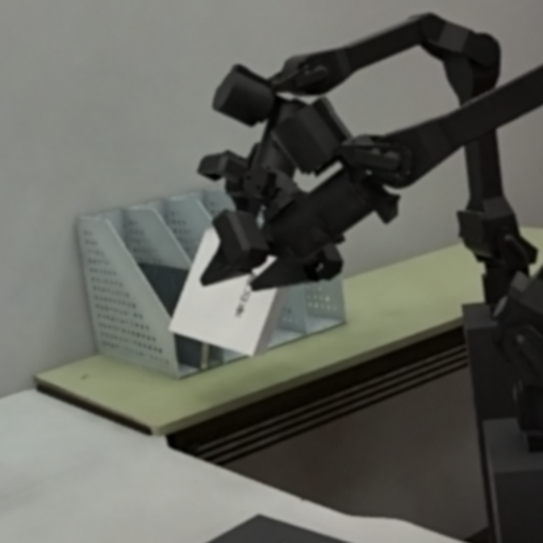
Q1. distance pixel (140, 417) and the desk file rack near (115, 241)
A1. 1.1 feet

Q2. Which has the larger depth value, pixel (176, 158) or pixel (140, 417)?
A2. pixel (176, 158)

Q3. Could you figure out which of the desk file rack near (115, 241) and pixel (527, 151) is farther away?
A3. pixel (527, 151)

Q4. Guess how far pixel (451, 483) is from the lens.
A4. 7.8 feet

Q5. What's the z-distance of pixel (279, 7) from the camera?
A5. 6.5 feet

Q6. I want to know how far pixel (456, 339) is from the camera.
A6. 5.8 feet

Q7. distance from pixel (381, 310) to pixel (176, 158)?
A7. 1.5 feet

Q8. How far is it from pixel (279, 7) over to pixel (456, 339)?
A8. 2.3 feet

